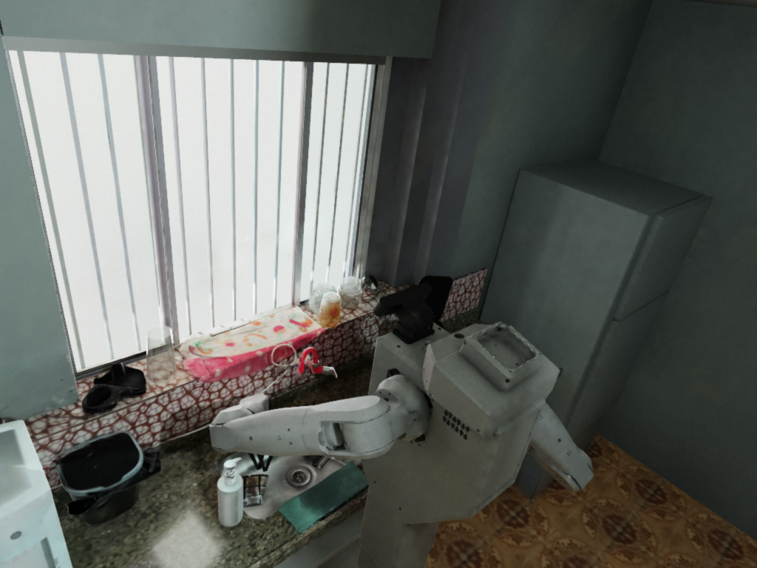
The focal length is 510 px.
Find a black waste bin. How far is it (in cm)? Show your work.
Pixel: (94, 469)
Opposite edges: (95, 440), (126, 511)
Size in the image = sqrt((126 - 95)^2 + (511 - 440)^2) = 77 px
True size: about 24.0 cm
Distance = focal length * true size / size in the image = 510 * 24.0 / 77 = 159.0 cm
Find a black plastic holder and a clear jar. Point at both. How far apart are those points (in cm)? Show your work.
Black plastic holder: pixel (105, 387), depth: about 156.3 cm
Clear jar: pixel (352, 287), depth: about 211.6 cm
Difference across the image: about 79.4 cm
Depth difference = 211.6 - 156.3 = 55.3 cm
Distance = sqrt(difference across the image^2 + depth difference^2) = sqrt(79.4^2 + 55.3^2) = 96.8 cm
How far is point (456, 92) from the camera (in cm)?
197.8
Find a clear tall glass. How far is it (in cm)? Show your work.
Pixel: (160, 346)
Opposite edges: (161, 325), (161, 383)
Size in the image = 383 - 325 = 58 px
True size: about 19.7 cm
Distance = focal length * true size / size in the image = 510 * 19.7 / 58 = 173.2 cm
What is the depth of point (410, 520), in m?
1.341
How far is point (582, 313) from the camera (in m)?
2.365
